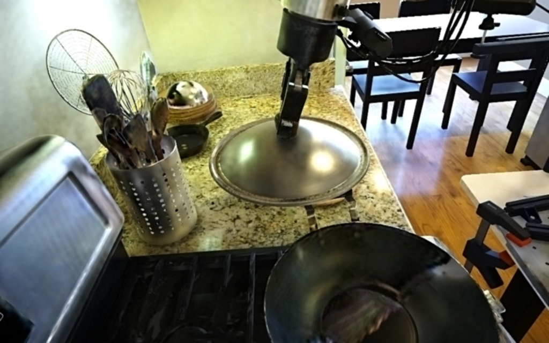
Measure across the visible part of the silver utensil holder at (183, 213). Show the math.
Real span ≈ 11.5 cm
Edges: (125, 203), (185, 177)
Apparent span = √((185 − 125)² + (203 − 177)²) = 65 px
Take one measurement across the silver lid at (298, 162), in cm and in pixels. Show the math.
Real span ≈ 26.4 cm
Edges: (212, 150), (367, 172)
Apparent span = √((367 − 212)² + (172 − 150)²) = 157 px
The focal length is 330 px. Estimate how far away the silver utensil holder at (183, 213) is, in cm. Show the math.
Depth = focal length × real span ÷ apparent span = 330 × 11.5 ÷ 65 = 58.4 cm
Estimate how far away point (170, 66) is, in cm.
116.3
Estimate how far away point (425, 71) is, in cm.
212.9
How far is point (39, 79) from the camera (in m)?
0.59
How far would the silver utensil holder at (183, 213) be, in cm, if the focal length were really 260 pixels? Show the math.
Depth = focal length × real span ÷ apparent span = 260 × 11.5 ÷ 65 = 46.0 cm
